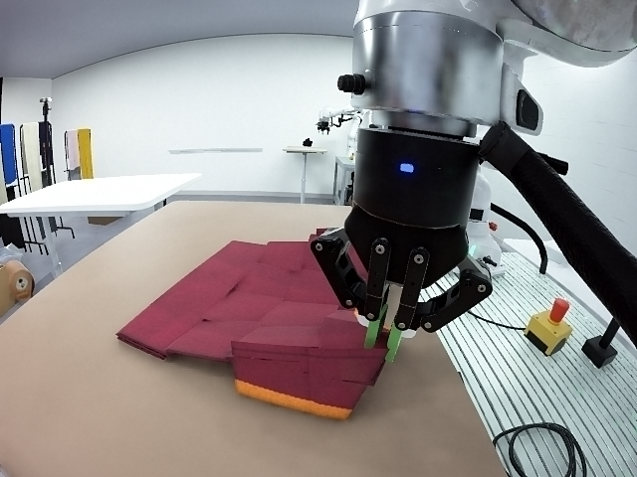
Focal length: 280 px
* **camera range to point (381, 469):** 15.1 centimeters
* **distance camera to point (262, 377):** 20.3 centimeters
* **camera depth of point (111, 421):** 15.3 centimeters
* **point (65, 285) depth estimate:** 31.7 centimeters
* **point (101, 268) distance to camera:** 38.2 centimeters
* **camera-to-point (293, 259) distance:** 43.1 centimeters
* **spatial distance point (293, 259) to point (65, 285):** 39.2 centimeters
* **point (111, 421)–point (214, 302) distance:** 19.0 centimeters
